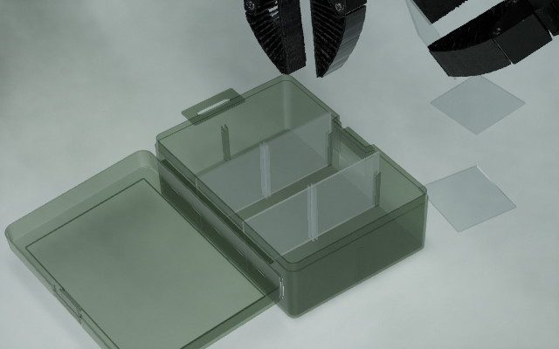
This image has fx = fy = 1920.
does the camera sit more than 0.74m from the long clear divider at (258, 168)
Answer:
Yes
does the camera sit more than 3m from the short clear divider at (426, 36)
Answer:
No
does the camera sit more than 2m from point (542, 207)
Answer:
No
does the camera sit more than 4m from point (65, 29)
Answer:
No
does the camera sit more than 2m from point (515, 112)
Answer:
No
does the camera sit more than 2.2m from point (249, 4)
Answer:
No
